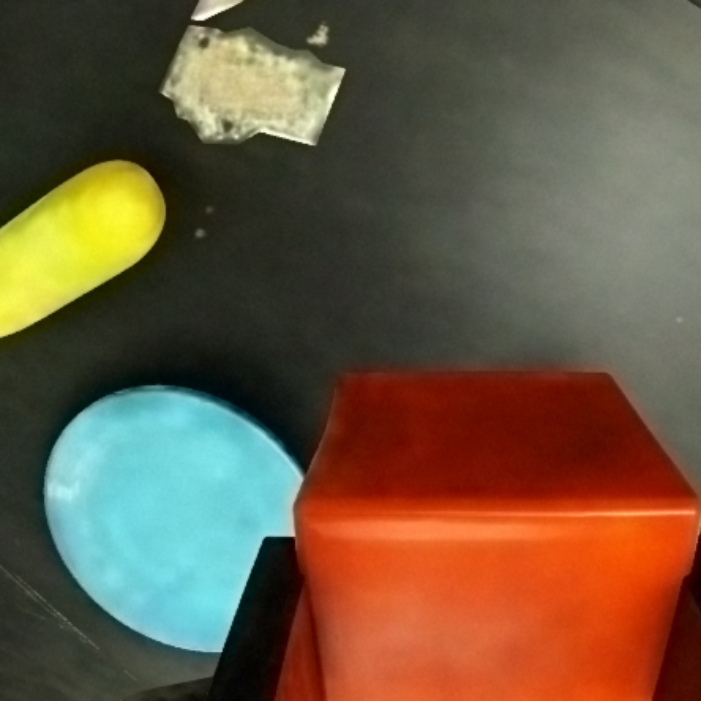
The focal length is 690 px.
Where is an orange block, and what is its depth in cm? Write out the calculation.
Pixel: (474, 632)
Edge pixels: (298, 569), (691, 569)
Size in the image = 691 − 298 = 393 px
Actual size ≈ 4.6 cm
Depth = focal length × actual size ÷ size in the image = 690 × 4.6 ÷ 393 = 8.1 cm
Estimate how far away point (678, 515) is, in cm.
7.4
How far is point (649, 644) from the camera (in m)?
0.082
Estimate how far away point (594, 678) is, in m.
0.084
